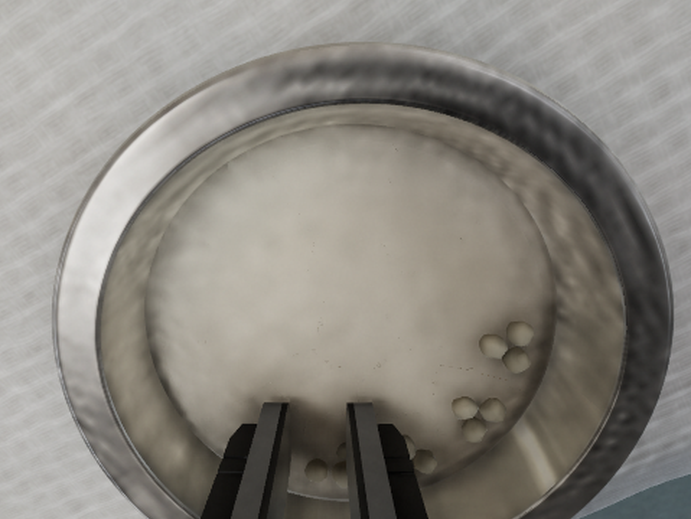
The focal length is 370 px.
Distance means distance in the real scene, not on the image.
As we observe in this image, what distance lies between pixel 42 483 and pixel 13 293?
0.253ft

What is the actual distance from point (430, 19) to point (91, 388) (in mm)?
125

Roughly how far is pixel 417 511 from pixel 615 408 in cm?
5.2

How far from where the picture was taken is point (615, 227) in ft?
0.253

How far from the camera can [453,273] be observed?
96 millimetres

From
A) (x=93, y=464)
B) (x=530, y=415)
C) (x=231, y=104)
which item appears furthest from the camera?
(x=93, y=464)

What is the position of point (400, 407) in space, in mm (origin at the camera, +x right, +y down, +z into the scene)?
(15, 40, 108)

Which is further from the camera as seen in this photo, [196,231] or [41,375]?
[41,375]

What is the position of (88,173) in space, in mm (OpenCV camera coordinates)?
(-77, -26, 106)

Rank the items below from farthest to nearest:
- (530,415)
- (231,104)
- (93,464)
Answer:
(93,464), (530,415), (231,104)

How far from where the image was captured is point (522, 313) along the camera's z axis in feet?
0.332

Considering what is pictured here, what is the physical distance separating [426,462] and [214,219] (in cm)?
8.8

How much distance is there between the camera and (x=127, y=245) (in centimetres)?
7.6

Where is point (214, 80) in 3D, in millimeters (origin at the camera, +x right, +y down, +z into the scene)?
(-24, -33, 64)

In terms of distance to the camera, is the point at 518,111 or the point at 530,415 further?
the point at 530,415

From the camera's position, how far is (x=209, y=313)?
9.6 cm

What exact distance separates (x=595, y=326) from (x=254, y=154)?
0.090m

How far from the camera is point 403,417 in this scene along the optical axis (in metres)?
0.109

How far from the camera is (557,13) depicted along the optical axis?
9.9cm

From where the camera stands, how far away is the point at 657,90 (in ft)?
0.350

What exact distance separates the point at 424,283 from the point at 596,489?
64mm

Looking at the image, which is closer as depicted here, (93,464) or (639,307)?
(639,307)

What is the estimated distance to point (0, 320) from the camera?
4.69 inches
